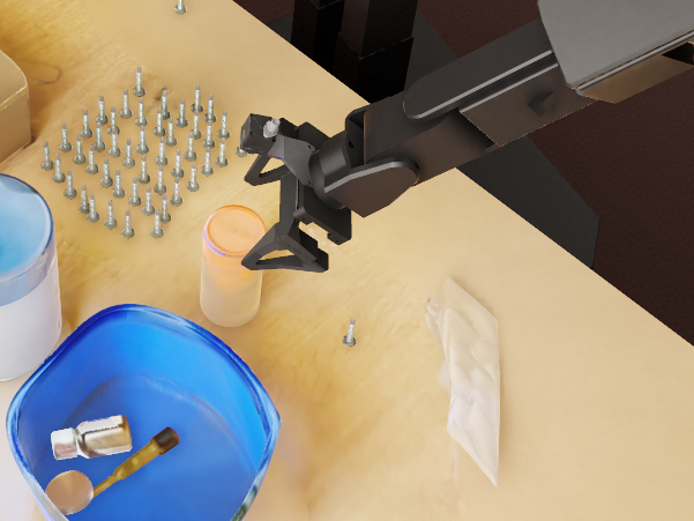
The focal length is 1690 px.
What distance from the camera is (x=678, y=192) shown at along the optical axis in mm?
2764

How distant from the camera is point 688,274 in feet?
8.76

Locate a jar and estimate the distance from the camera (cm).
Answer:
(225, 297), 161.1 cm

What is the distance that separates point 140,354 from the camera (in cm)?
158.2

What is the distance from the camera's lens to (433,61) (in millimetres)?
2539

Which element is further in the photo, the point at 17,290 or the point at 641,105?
the point at 641,105

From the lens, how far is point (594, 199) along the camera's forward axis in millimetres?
2738

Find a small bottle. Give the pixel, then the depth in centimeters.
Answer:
(111, 433), 153.8 centimeters

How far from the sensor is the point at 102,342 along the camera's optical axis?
1553 mm

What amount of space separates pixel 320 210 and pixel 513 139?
18.7 cm

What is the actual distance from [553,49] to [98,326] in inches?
19.27

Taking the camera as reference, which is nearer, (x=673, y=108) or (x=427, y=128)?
(x=427, y=128)

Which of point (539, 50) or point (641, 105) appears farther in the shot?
point (641, 105)

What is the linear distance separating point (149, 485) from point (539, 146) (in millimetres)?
1397

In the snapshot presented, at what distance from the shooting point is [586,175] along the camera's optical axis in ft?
9.07

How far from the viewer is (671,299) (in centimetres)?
263.8

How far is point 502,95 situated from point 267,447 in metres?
0.36

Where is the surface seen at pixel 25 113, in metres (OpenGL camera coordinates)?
(-0.328, 0.150, -1.730)

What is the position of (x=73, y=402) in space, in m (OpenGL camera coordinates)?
(-0.253, -0.131, -1.567)

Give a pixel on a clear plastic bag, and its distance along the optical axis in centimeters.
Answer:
(482,409), 158.4 centimeters
